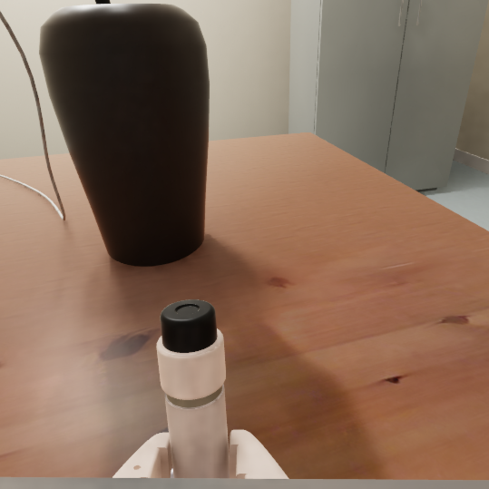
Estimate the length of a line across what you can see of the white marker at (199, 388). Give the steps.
Actual span ≈ 1.5 cm
Opposite edges: (164, 391), (223, 387)
Apparent span = √((223 - 164)² + (391 - 387)²) = 59 px
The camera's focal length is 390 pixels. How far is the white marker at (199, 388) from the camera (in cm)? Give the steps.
Distance from the camera = focal length · actual span / apparent span = 390 · 1.5 / 59 = 9.9 cm
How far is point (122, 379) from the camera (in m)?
0.30
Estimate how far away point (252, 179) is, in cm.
67.7
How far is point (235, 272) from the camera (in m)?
0.42
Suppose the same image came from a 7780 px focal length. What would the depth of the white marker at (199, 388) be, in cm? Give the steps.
Distance from the camera = focal length · actual span / apparent span = 7780 · 1.5 / 59 = 197.8 cm
